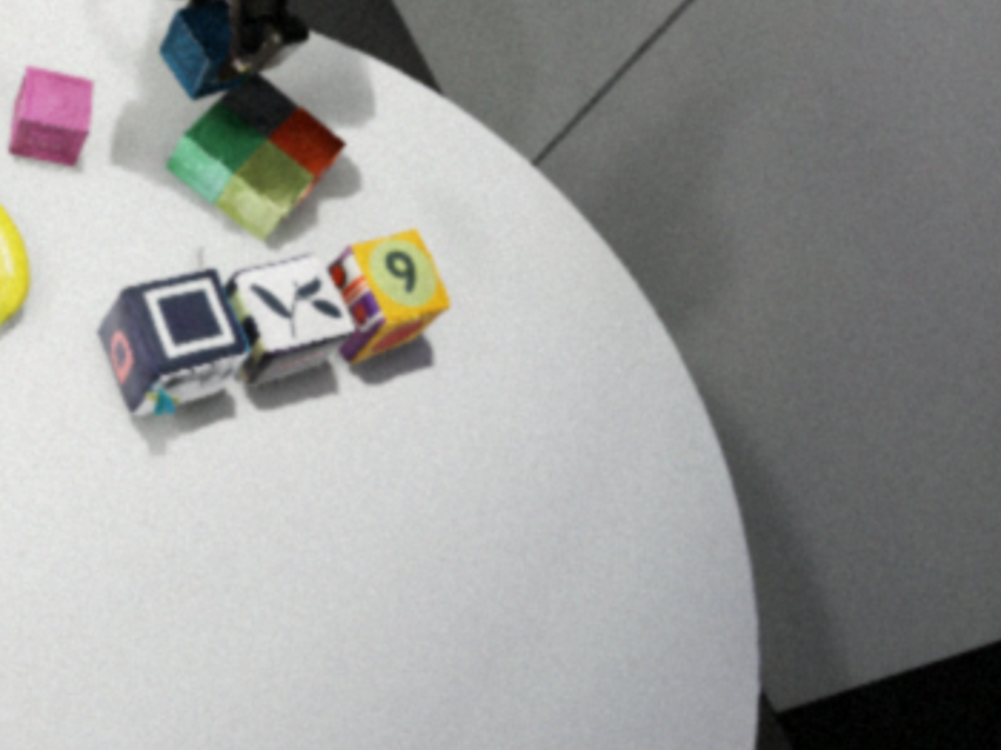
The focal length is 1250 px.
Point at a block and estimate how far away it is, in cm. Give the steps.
Location: (167, 339)
Endpoints: (109, 365), (236, 314)
Span in pixels = sqrt((236 - 109)^2 + (365 - 314)^2) = 137 px
True span ≈ 10.6 cm
Depth = focal length * true span / span in pixels = 1250 * 10.6 / 137 = 96.7 cm
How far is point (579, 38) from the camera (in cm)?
203.7
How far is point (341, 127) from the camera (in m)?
1.21
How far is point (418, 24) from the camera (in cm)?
235.1
